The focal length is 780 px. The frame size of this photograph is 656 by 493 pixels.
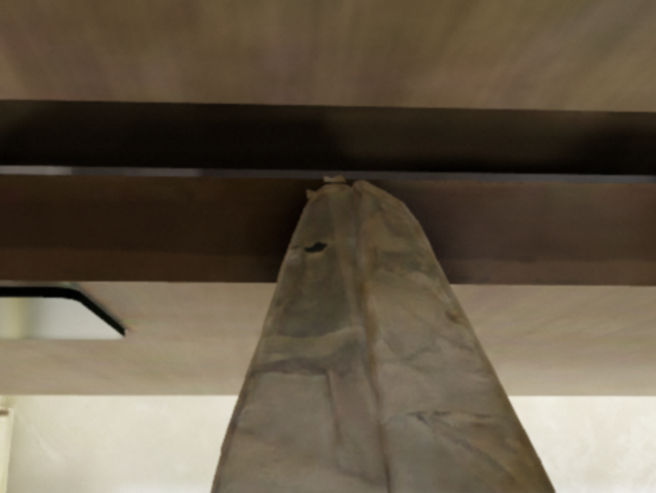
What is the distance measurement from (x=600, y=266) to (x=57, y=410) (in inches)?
20.95

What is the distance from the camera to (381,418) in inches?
3.08

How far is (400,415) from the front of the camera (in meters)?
0.078

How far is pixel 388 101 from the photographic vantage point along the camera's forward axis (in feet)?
0.318

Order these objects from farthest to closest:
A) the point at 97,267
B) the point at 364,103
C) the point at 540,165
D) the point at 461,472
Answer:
1. the point at 540,165
2. the point at 97,267
3. the point at 364,103
4. the point at 461,472

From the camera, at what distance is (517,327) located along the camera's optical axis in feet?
0.566

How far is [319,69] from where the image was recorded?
88 mm

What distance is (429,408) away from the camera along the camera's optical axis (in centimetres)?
7.9

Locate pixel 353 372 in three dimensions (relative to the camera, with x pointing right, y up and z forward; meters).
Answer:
(0.003, -0.014, 0.084)

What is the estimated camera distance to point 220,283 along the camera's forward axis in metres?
0.126

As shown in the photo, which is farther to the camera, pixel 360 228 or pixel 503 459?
pixel 360 228

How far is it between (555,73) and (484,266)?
0.045 metres

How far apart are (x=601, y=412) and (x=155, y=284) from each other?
0.559 metres

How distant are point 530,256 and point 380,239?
1.32 inches

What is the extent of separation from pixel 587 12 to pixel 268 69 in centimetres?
3.5

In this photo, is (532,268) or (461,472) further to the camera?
(532,268)

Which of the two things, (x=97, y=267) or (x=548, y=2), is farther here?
(x=97, y=267)

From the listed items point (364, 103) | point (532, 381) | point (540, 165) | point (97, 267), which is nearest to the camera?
point (364, 103)

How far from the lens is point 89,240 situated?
12.5cm

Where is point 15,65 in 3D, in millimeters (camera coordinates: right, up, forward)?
(-35, 21, 87)

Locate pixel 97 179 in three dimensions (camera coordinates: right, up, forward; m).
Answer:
(-0.038, 0.011, 0.128)

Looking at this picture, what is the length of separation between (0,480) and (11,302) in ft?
1.600

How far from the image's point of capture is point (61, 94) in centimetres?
9.4
